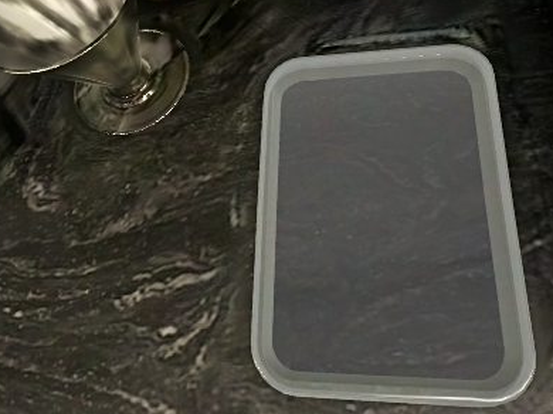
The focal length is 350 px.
Input: How far is the point at 543,138 to the silver conical vessel near 36,16 (cm)?
Output: 34.5
Input: What's the depth to the silver conical vessel near 36,16 (cm)?
Output: 25.4
Input: the depth at the plastic tub lid near 400,251 (cm)?
Output: 21.1
Input: Please determine whether the point at 172,380 is closer to the camera than the point at 64,121. True or false?
Output: true
Input: does the camera sit more than 30cm from the point at 543,138
True or false?
Output: false
